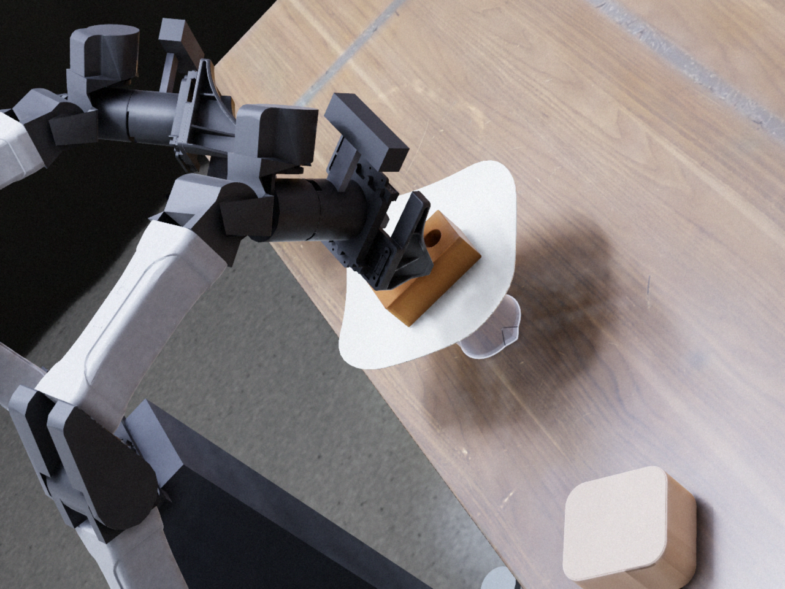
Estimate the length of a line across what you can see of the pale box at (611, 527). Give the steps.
Actual size ≈ 11.5 cm
Endpoints: (564, 527), (696, 527)
Size in pixels = 696 − 564 = 132 px
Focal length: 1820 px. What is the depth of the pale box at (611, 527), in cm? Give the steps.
Depth = focal length × actual size ÷ size in pixels = 1820 × 11.5 ÷ 132 = 158.6 cm
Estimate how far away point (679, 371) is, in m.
1.682
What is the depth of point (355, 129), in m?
1.623
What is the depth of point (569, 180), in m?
1.904
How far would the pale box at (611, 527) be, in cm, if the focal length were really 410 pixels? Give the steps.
Depth = focal length × actual size ÷ size in pixels = 410 × 11.5 ÷ 132 = 35.7 cm
